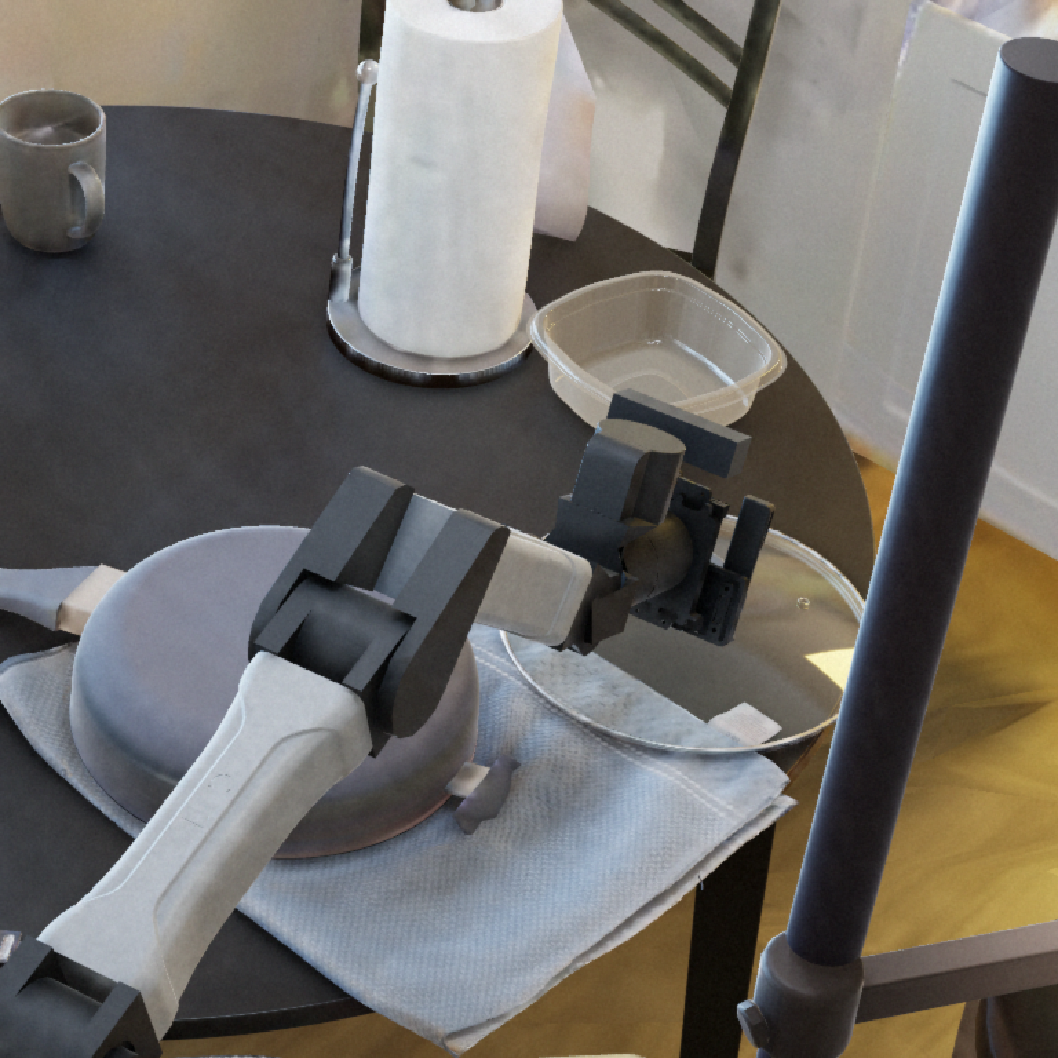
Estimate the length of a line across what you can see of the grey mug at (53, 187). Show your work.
Physical size ~ 13.0 cm
Edges: (53, 89), (53, 252)
Apparent size = 252 - 89 = 163 px
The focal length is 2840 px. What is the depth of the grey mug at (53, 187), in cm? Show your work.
Depth = focal length * physical size / apparent size = 2840 * 13.0 / 163 = 226.5 cm
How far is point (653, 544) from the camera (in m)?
1.80
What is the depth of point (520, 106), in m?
2.08
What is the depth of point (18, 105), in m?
2.26
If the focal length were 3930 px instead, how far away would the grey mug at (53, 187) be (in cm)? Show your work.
Depth = focal length * physical size / apparent size = 3930 * 13.0 / 163 = 313.4 cm
